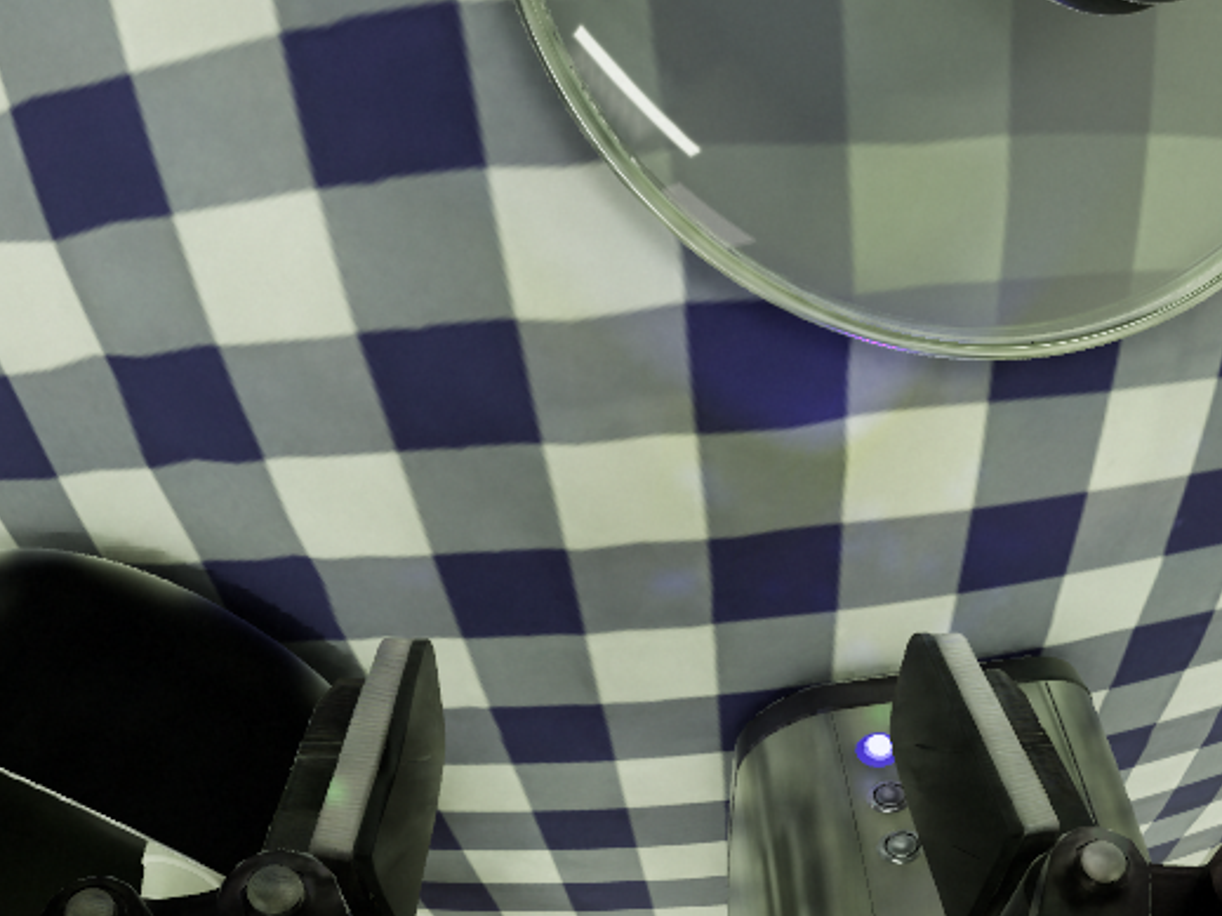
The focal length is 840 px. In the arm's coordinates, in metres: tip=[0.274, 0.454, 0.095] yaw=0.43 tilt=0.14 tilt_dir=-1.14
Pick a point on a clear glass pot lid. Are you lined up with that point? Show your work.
Clear glass pot lid: pixel (947, 57)
Where the gripper would land: (645, 302)
Offset right in the image ≈ 0.060 m
Offset up in the image ≈ 0.070 m
Image right, in the arm's axes = (cos(yaw), sin(yaw)) = (cos(0.43), sin(0.43)) = (0.909, 0.417)
Image up, in the arm's axes = (-sin(yaw), cos(yaw)) = (-0.417, 0.909)
Move = offset right * image right + offset up * image up = 0.060 * (0.909, 0.417) + 0.070 * (-0.417, 0.909) = (0.025, 0.089) m
Goal = tip + move = (0.274, 0.454) + (0.025, 0.089) = (0.299, 0.543) m
Distance to move = sqrt(0.025^2 + 0.089^2) = 0.092 m
Lined up (within 0.02 m)? 0.092 >= 0.02, so no
